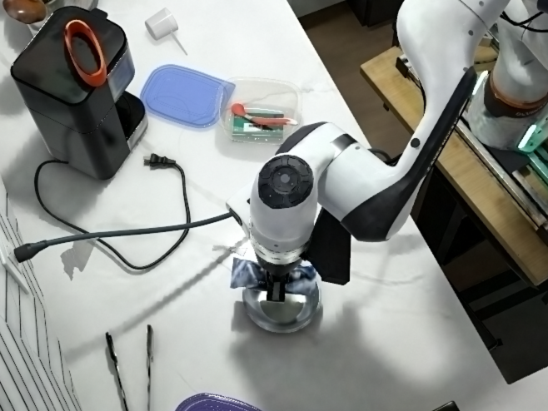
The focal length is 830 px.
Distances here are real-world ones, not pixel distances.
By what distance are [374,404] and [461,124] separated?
0.67 m

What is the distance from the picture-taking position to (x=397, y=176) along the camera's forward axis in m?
1.04

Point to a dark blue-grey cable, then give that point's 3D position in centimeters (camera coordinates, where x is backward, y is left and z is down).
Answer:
(21, 255), at (-116.1, 35.5, 7.1)

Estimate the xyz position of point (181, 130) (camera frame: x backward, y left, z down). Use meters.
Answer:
(-1.527, 0.172, -0.139)

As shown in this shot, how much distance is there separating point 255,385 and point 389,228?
1.378 feet

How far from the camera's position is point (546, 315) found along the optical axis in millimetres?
2322

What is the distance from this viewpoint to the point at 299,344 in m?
1.35

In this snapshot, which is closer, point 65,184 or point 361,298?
point 361,298

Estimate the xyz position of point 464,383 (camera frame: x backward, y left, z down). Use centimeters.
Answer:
(-132.5, -30.6, 28.6)

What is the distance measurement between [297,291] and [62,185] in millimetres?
481

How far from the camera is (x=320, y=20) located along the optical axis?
2774 millimetres

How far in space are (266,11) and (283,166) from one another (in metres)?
0.72

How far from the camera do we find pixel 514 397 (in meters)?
1.31

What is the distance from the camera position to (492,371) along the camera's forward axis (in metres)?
1.33

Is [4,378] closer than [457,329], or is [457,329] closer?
[4,378]

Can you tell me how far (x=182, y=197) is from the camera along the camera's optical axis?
1467 millimetres

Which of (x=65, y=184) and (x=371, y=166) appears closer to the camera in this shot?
(x=371, y=166)

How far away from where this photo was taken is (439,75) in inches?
40.26

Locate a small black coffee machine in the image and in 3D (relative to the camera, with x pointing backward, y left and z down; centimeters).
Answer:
(95, 116), at (-131.0, 28.3, -14.1)
